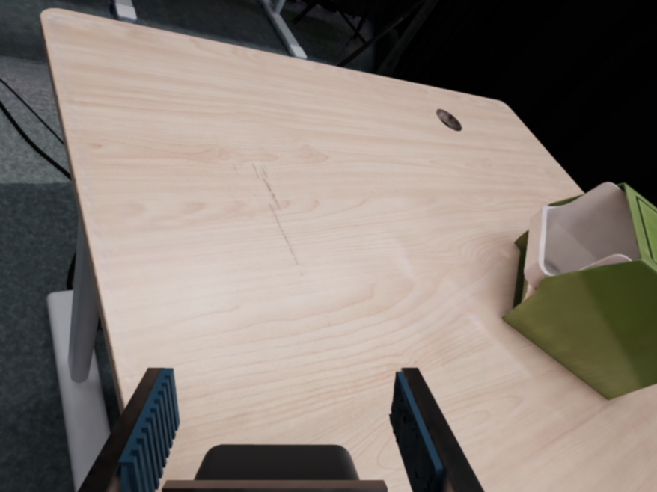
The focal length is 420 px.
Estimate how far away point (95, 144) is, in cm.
32.6
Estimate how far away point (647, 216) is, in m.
0.396
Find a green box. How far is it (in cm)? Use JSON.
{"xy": [604, 316], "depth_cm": 37.1}
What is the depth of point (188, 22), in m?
1.689
